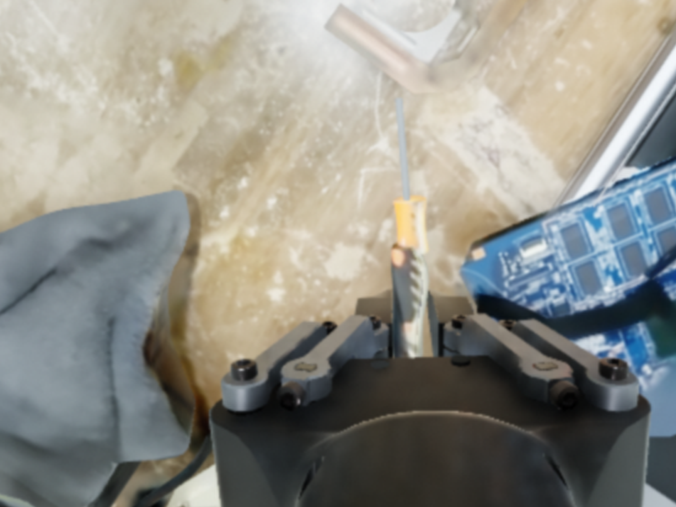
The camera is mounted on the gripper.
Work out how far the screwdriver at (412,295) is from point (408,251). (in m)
Looks like 0.018m.
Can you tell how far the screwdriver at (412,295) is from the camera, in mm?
I'd say 221mm.
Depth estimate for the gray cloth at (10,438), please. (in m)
It's roughly 0.213m from the lens.
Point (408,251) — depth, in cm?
About 21.6cm.
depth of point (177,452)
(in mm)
I'd estimate 250mm.
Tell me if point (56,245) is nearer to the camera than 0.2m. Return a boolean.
False
